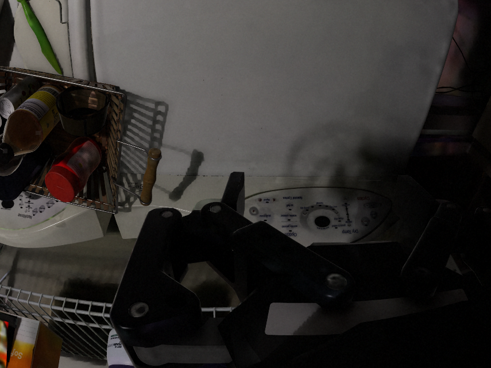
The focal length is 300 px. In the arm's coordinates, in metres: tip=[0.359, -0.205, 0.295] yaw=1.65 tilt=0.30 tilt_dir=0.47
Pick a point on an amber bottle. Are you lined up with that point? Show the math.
Amber bottle: at (20, 131)
Spot straight below the gripper: (261, 35)
Gap right in the picture ~ -0.363 m
Gap up in the picture ~ -0.062 m
Picture right, in the arm's axes = (cos(yaw), sin(yaw)) = (cos(1.65), sin(1.65)) = (-0.079, 0.997)
Picture up, in the arm's axes = (-sin(yaw), cos(yaw)) = (-0.997, -0.079)
Move = gap right * picture right + gap up * picture up = -0.363 * (-0.079, 0.997) + (-0.062) * (-0.997, -0.079) = (0.090, -0.357) m
Goal = tip + move = (0.359, -0.205) + (0.090, -0.357) = (0.449, -0.562) m
Distance to move = sqrt(0.090**2 + (-0.357)**2) = 0.368 m
Lined up (within 0.02 m)? 0.368 >= 0.02, so no
